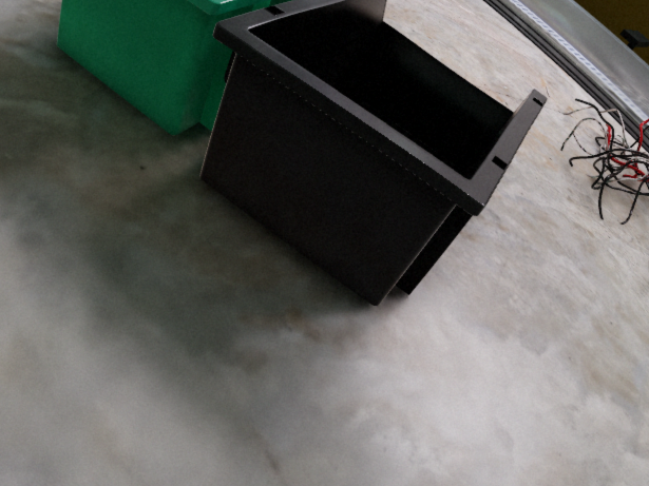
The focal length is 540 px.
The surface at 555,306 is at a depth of 283 mm.
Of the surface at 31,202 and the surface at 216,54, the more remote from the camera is the surface at 216,54.
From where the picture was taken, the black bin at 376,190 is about 201 mm away.
